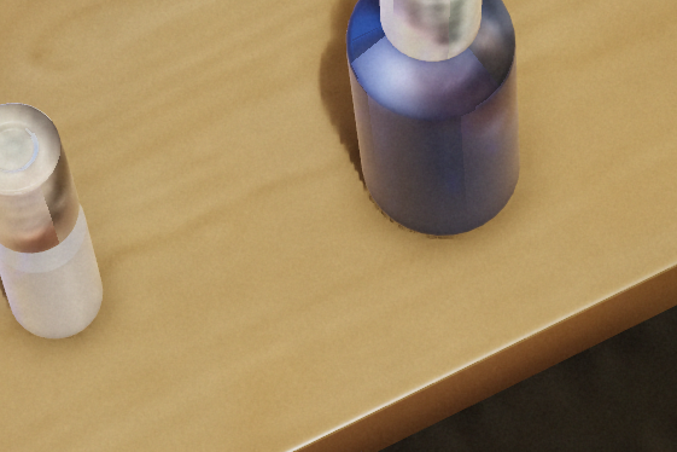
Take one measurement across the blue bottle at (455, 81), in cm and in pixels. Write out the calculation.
Real size ≈ 3.4 cm
Edge pixels: (351, 85), (517, 79)
Apparent size = √((517 - 351)² + (85 - 79)²) = 166 px
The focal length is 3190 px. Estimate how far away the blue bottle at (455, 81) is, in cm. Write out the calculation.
Depth = focal length × real size / apparent size = 3190 × 3.4 / 166 = 65.3 cm
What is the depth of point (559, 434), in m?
1.470
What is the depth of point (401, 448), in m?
1.471
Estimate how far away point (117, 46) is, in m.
0.732
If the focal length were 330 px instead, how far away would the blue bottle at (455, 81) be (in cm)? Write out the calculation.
Depth = focal length × real size / apparent size = 330 × 3.4 / 166 = 6.8 cm
